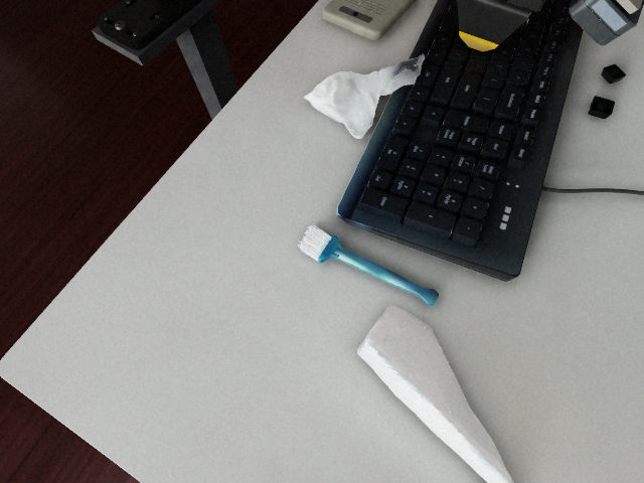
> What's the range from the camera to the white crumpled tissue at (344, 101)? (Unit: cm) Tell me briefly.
35.8 centimetres from the camera.
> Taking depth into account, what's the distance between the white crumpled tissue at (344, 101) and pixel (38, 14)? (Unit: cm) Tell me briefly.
roughly 198.5 centimetres
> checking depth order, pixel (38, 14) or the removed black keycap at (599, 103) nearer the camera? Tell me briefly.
Looks like the removed black keycap at (599, 103).
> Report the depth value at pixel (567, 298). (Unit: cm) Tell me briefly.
Maybe 28.8 centimetres.
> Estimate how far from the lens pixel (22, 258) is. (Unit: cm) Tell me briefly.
118.0 centimetres.
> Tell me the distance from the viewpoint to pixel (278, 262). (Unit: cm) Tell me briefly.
Somewhere near 31.5 centimetres.
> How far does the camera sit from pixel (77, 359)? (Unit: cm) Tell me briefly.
Depth: 29.2 centimetres.
